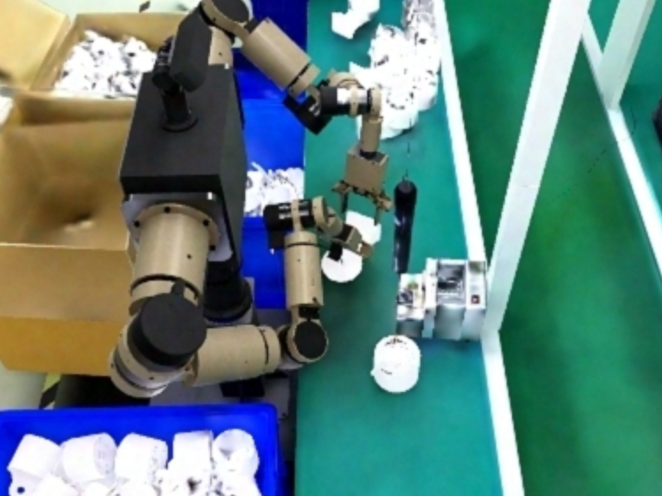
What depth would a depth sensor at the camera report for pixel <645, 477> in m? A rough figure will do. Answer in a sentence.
Pixel <645, 477> sits about 1.5 m away.
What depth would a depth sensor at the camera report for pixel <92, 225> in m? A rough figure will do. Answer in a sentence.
Pixel <92, 225> sits about 2.4 m away.
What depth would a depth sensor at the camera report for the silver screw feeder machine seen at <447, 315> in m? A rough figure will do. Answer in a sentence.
The silver screw feeder machine seen at <447, 315> sits about 1.6 m away.
